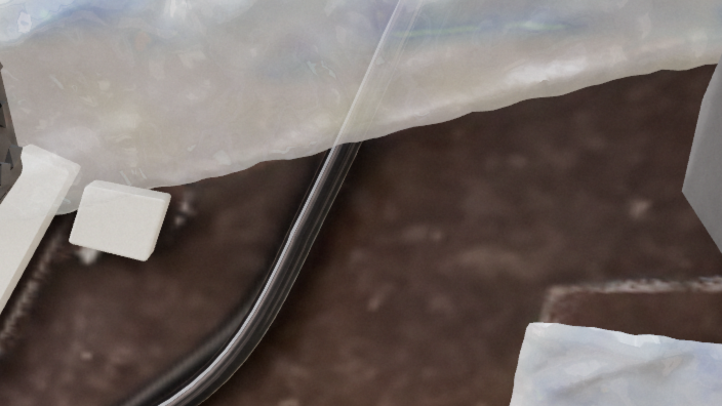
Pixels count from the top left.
[request] Looking at this photo, what's the depth of the black cord seen at (209, 378)?
A) 18.4 cm
B) 34.2 cm
[reply] A
[request] Looking at this photo, what's the depth of the spot at pixel (151, 388)?
A) 19.2 cm
B) 37.1 cm
[reply] A
[request] Looking at this photo, what's the depth of the small white block seen at (136, 219)?
A) 11.2 cm
B) 17.5 cm
[reply] B
[request] Looking at this photo, what's the depth of the spot at pixel (354, 348)?
A) 19.2 cm
B) 13.7 cm
[reply] A
[request] Looking at this photo, what's the depth of the spot at pixel (492, 388)?
A) 57.8 cm
B) 33.6 cm
C) 19.6 cm
[reply] C
[request] Looking at this photo, what's the depth of the spot at pixel (176, 322)?
A) 9.6 cm
B) 18.8 cm
[reply] B
[request] The spot at pixel (129, 344) is how far from the camera?
A) 18.9 cm
B) 27.1 cm
[reply] A
